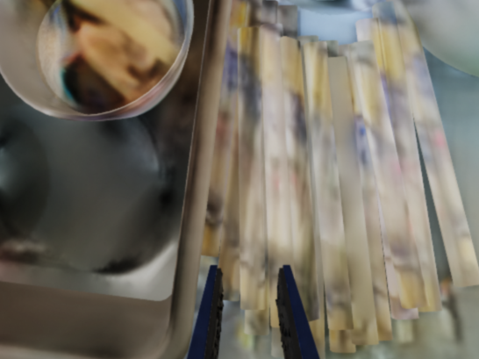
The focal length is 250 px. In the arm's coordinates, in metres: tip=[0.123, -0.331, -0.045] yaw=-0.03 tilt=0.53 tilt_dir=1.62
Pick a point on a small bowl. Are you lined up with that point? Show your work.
Small bowl: pixel (69, 5)
Spot straight below the gripper: (251, 269)
Error right in the image ≈ -0.121 m
Error up in the image ≈ 0.178 m
Image right, in the arm's axes = (cos(yaw), sin(yaw)) = (cos(-0.03), sin(-0.03)) = (1.000, -0.030)
Image up, in the arm's axes = (-sin(yaw), cos(yaw)) = (0.030, 1.000)
Move = error right × image right + error up × image up = -0.121 × (1.000, -0.030) + 0.178 × (0.030, 1.000) = (-0.116, 0.182) m
Goal = tip + move = (0.123, -0.331) + (-0.116, 0.182) = (0.007, -0.149) m
Length of the move = √((-0.116)² + 0.182²) = 0.216 m
Lined up (within 0.02 m)? 0.216 ≥ 0.02, so no
